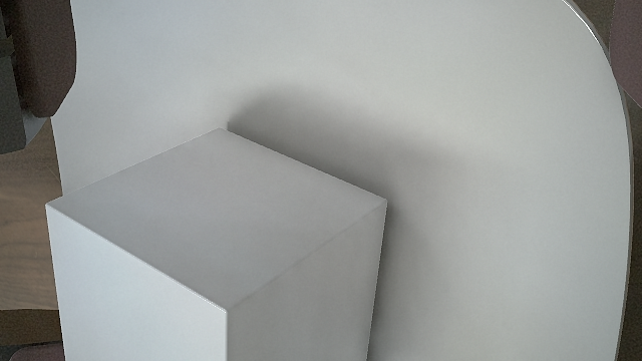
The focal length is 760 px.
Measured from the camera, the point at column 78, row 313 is 21 cm away.
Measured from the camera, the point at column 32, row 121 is 12 cm away.
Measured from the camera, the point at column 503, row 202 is 19 cm away.
